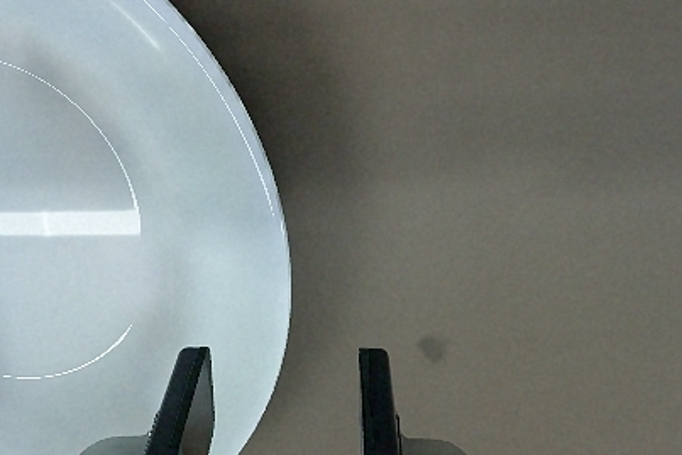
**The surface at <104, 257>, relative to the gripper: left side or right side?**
left

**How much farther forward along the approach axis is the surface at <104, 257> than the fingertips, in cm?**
8.3

